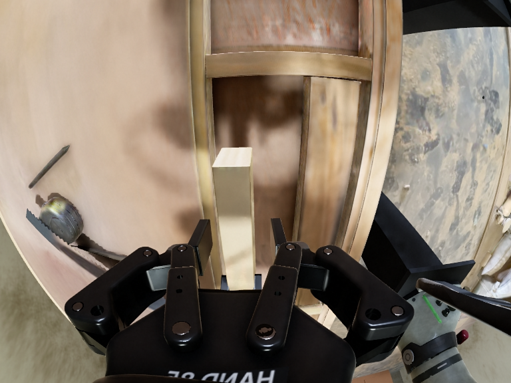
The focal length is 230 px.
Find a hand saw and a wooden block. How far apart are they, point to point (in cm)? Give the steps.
Hand saw: pixel (72, 253), depth ≈ 25.7 cm
Wooden block: pixel (233, 219), depth ≈ 14.2 cm
Offset across the image ≈ 26.1 cm
Depth offset = 25.7 - 14.2 = 11.5 cm
Total distance = √(offset across the image² + depth offset²) = √(26.1² + 11.5²) = 28.5 cm
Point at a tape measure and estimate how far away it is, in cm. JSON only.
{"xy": [60, 209], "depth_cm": 23.7}
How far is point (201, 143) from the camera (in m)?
0.227
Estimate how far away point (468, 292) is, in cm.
7.8
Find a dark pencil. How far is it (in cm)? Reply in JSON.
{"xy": [57, 158], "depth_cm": 21.7}
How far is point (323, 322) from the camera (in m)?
0.383
